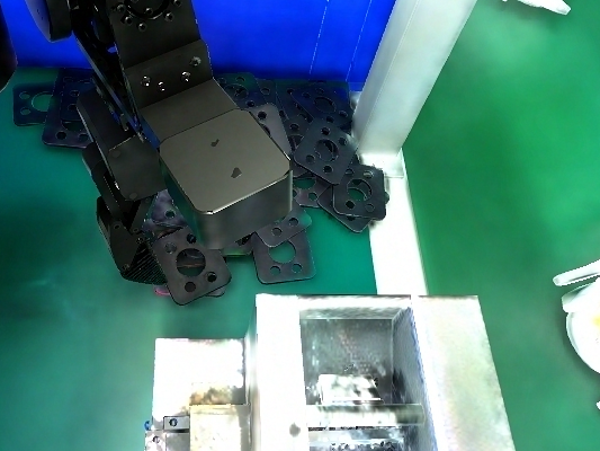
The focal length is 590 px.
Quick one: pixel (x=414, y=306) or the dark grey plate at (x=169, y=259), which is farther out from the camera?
the dark grey plate at (x=169, y=259)
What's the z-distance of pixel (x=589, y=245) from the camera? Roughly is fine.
59 cm
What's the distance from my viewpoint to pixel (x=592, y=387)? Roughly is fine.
51 cm
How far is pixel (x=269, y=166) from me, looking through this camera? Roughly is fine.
24 cm
